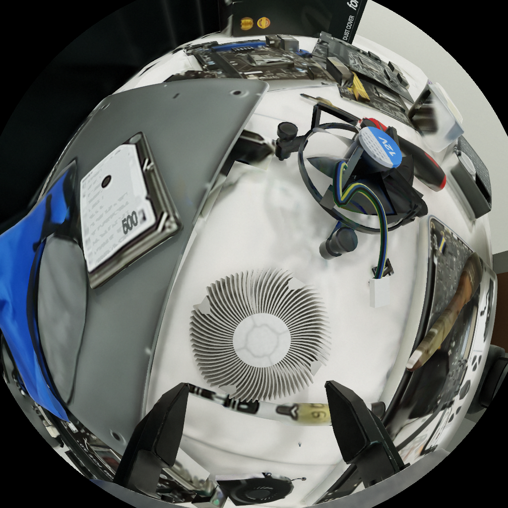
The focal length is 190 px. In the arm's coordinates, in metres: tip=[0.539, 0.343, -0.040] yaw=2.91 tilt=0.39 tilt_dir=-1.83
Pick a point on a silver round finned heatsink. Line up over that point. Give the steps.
Silver round finned heatsink: at (245, 341)
Where the gripper would land: (258, 374)
Offset right in the image ≈ -0.009 m
Offset up in the image ≈ 0.031 m
Image right, in the arm's axes = (cos(yaw), sin(yaw)) = (cos(2.91), sin(2.91)) = (-0.973, 0.230)
Image up, in the arm's axes = (-sin(yaw), cos(yaw)) = (-0.230, -0.973)
Move = offset right * image right + offset up * image up = -0.009 * (-0.973, 0.230) + 0.031 * (-0.230, -0.973) = (0.002, -0.032) m
New position = tip + move = (0.539, 0.343) + (0.002, -0.032) = (0.541, 0.311) m
Distance to move = sqrt(0.002^2 + (-0.032)^2) = 0.032 m
Lined up already (within 0.02 m)? 0.032 >= 0.02, so no
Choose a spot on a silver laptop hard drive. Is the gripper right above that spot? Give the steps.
Silver laptop hard drive: at (115, 240)
Where the gripper would land: (258, 374)
Offset right in the image ≈ -0.080 m
Offset up in the image ≈ 0.083 m
Image right, in the arm's axes = (cos(yaw), sin(yaw)) = (cos(2.91), sin(2.91)) = (-0.973, 0.230)
Image up, in the arm's axes = (-sin(yaw), cos(yaw)) = (-0.230, -0.973)
Move = offset right * image right + offset up * image up = -0.080 * (-0.973, 0.230) + 0.083 * (-0.230, -0.973) = (0.059, -0.099) m
New position = tip + move = (0.539, 0.343) + (0.059, -0.099) = (0.598, 0.244) m
Distance to move = sqrt(0.059^2 + (-0.099)^2) = 0.115 m
Lined up (within 0.02 m)? 0.115 >= 0.02, so no
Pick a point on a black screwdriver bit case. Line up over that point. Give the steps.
Black screwdriver bit case: at (449, 163)
Where the gripper would land: (258, 374)
Offset right in the image ≈ 0.254 m
Offset up in the image ≈ 0.205 m
Image right, in the arm's axes = (cos(yaw), sin(yaw)) = (cos(2.91), sin(2.91)) = (-0.973, 0.230)
Image up, in the arm's axes = (-sin(yaw), cos(yaw)) = (-0.230, -0.973)
Move = offset right * image right + offset up * image up = 0.254 * (-0.973, 0.230) + 0.205 * (-0.230, -0.973) = (-0.294, -0.141) m
New position = tip + move = (0.539, 0.343) + (-0.294, -0.141) = (0.245, 0.202) m
Distance to move = sqrt((-0.294)^2 + (-0.141)^2) = 0.326 m
Lined up already (within 0.02 m)? 0.326 >= 0.02, so no
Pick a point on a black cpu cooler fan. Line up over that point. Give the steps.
Black cpu cooler fan: at (376, 163)
Where the gripper would land: (258, 374)
Offset right in the image ≈ 0.067 m
Offset up in the image ≈ 0.129 m
Image right, in the arm's axes = (cos(yaw), sin(yaw)) = (cos(2.91), sin(2.91)) = (-0.973, 0.230)
Image up, in the arm's axes = (-sin(yaw), cos(yaw)) = (-0.230, -0.973)
Move = offset right * image right + offset up * image up = 0.067 * (-0.973, 0.230) + 0.129 * (-0.230, -0.973) = (-0.095, -0.110) m
New position = tip + move = (0.539, 0.343) + (-0.095, -0.110) = (0.444, 0.233) m
Distance to move = sqrt((-0.095)^2 + (-0.110)^2) = 0.145 m
Lined up already (within 0.02 m)? 0.145 >= 0.02, so no
